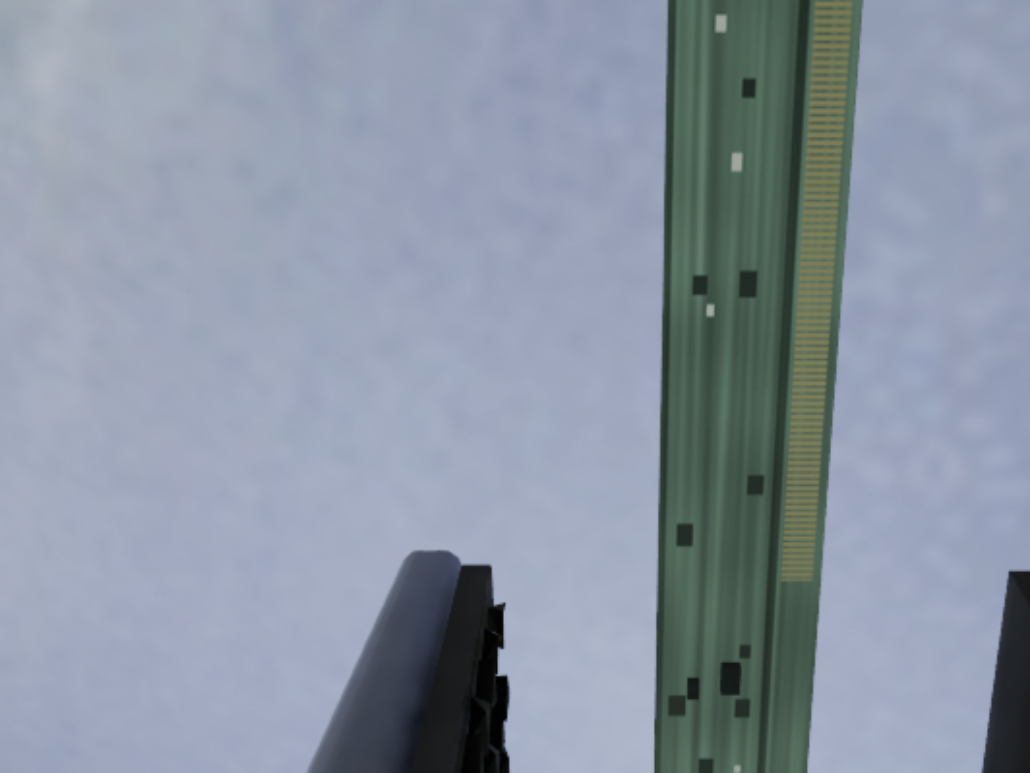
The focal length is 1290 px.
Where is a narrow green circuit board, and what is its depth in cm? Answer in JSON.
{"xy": [748, 715], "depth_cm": 10.1}
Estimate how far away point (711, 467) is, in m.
0.09
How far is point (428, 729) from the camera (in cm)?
7.0
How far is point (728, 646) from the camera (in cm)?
9.8
